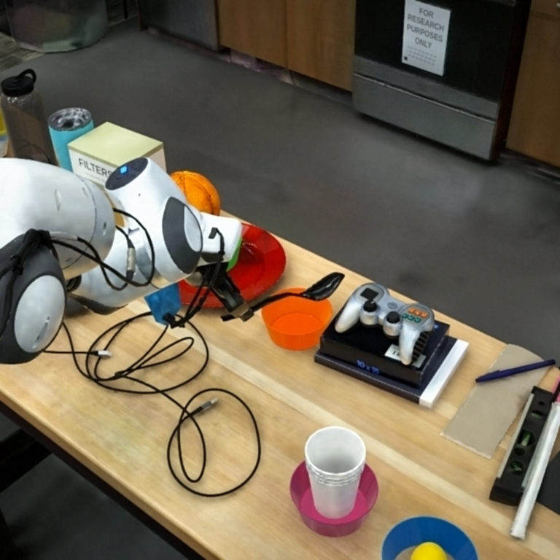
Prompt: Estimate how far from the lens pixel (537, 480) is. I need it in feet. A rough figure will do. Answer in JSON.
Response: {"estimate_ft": 4}

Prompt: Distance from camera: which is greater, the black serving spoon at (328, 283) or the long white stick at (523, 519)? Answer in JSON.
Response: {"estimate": "black serving spoon"}

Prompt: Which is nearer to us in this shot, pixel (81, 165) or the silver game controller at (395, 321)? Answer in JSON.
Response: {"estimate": "silver game controller at (395, 321)"}

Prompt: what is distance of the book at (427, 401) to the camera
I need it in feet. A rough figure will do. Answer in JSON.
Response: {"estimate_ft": 4}

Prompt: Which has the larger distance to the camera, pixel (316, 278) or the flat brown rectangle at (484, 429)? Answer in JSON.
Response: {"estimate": "pixel (316, 278)"}

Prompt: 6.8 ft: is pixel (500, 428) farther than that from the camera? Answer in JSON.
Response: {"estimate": false}

